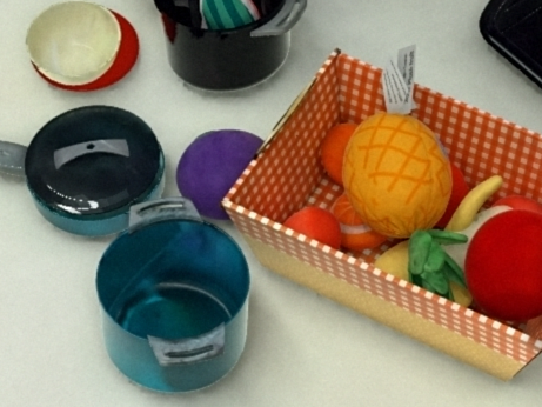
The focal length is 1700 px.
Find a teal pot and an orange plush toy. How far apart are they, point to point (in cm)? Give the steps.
Teal pot: at (161, 332), depth ≈ 132.1 cm
Orange plush toy: at (389, 173), depth ≈ 126.8 cm
Difference across the image ≈ 21.4 cm
Depth difference = 132.1 − 126.8 = 5.3 cm
Straight-line distance = √(difference across the image² + depth difference²) = √(21.4² + 5.3²) = 22.0 cm
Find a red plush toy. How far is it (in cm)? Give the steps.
Location: (499, 259)
Edges: (514, 209), (514, 322)
Apparent size = 322 − 209 = 113 px
Physical size ≈ 8.3 cm
Depth = focal length × physical size / apparent size = 1700 × 8.3 / 113 = 124.9 cm
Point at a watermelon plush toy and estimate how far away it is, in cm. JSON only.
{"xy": [214, 9], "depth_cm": 138.7}
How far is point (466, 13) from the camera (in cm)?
152.9
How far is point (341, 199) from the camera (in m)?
1.35
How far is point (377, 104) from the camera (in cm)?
137.4
